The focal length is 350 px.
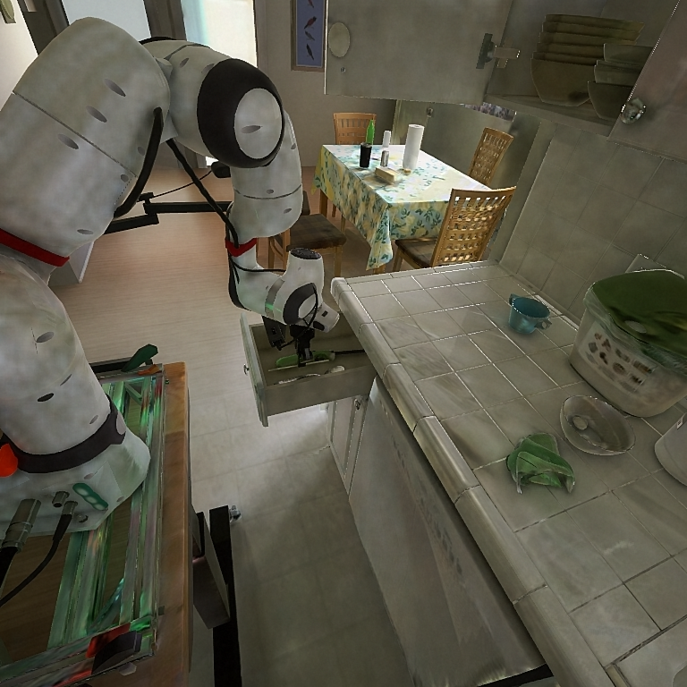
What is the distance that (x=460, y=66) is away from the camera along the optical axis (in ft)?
2.58

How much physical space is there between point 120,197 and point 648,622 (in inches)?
33.83

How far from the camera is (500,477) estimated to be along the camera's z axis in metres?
0.63

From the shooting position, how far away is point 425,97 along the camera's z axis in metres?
0.81

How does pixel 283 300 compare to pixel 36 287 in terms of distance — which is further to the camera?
pixel 283 300

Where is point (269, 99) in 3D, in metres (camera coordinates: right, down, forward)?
(-0.080, -0.263, 0.379)

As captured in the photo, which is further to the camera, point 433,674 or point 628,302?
point 433,674

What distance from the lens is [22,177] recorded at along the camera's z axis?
1.001ft

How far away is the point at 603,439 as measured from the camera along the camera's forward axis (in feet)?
2.30

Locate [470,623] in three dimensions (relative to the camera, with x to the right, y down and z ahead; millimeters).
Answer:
(235, 516, 648)

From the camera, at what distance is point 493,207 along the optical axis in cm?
196.7

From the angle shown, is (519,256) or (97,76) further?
(519,256)

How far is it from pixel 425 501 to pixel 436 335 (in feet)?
1.33

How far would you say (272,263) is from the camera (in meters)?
2.65

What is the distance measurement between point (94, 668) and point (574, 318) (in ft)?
4.01

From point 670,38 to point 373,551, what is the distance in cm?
133.8

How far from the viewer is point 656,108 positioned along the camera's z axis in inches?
20.43
